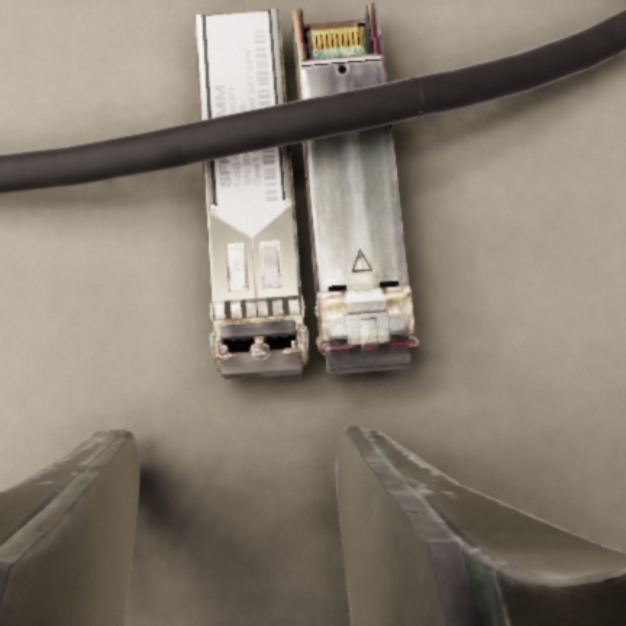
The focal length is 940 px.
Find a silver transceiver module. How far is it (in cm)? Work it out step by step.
Position in the image: (264, 283)
Edges: (208, 265), (298, 259)
Size in pixels = sqrt((298 - 208)^2 + (265 - 259)^2) = 90 px
True size: about 1.4 cm
Distance = focal length * true size / size in pixels = 940 * 1.4 / 90 = 14.6 cm
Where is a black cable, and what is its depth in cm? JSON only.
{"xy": [319, 120], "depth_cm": 13.7}
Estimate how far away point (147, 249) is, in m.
0.153
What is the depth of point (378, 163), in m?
0.144
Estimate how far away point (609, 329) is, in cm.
14.8
